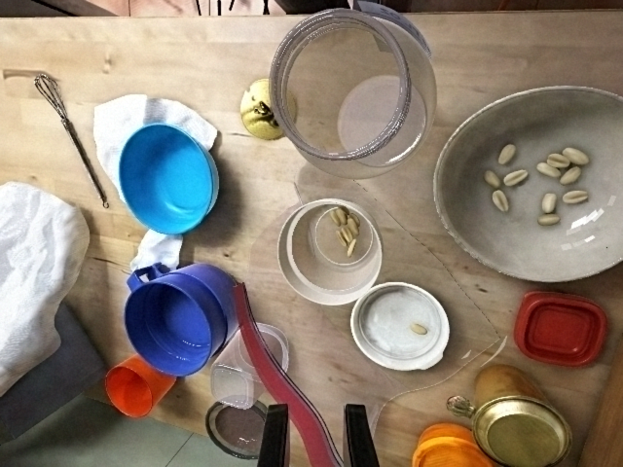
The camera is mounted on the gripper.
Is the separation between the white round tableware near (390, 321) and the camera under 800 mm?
Yes

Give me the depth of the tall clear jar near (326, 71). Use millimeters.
About 241 mm

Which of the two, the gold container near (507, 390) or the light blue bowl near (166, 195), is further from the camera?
The light blue bowl

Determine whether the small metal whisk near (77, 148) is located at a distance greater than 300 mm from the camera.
Yes

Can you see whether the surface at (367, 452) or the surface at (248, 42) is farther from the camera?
The surface at (248, 42)

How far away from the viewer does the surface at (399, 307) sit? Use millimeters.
About 353 mm

